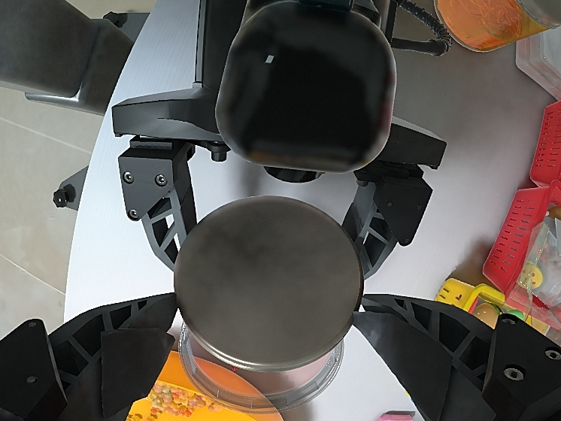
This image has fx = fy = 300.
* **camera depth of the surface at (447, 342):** 3.1 inches.
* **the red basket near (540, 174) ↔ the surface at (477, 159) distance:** 3.1 inches.
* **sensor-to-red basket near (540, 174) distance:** 8.3 inches.
